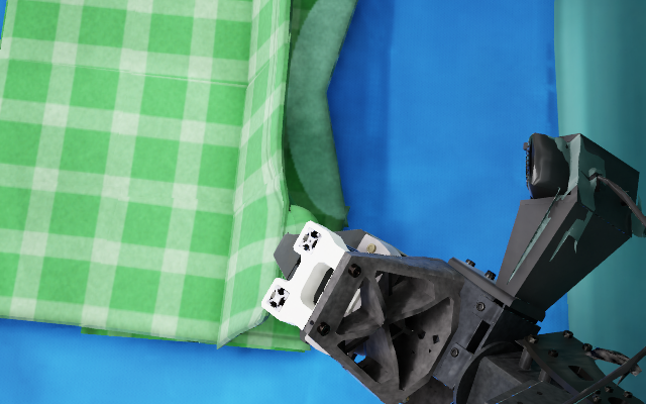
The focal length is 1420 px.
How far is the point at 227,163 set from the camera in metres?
0.841

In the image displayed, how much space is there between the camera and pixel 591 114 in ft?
2.799

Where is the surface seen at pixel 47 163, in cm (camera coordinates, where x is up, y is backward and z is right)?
(2.3, -83.3, -16.1)

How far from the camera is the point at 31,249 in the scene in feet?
2.670

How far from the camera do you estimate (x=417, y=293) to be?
0.651 m

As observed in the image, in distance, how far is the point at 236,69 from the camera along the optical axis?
0.863 m

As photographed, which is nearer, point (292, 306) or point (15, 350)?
point (292, 306)

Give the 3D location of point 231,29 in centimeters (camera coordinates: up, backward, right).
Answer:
(10.5, -87.1, -5.6)

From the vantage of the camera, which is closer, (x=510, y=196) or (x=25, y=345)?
(x=25, y=345)

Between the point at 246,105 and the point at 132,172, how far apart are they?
0.079 meters

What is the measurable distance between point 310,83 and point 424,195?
0.098 metres

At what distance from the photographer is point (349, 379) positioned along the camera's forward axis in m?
0.816

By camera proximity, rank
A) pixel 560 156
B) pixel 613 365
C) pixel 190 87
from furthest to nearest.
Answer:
pixel 190 87
pixel 613 365
pixel 560 156

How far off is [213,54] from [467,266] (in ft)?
0.895

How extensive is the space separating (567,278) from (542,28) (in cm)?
29.4

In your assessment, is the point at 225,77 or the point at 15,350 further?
the point at 225,77

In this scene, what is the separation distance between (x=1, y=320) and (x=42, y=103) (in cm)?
13.2

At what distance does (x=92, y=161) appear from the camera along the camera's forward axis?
83.6 cm

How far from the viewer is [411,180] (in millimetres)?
859

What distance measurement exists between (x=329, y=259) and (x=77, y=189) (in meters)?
0.247

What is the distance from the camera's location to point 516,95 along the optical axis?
2.898 ft

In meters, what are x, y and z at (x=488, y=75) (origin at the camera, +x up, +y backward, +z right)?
(0.079, -0.886, 0.103)

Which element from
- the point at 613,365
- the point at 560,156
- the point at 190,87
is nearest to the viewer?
the point at 560,156
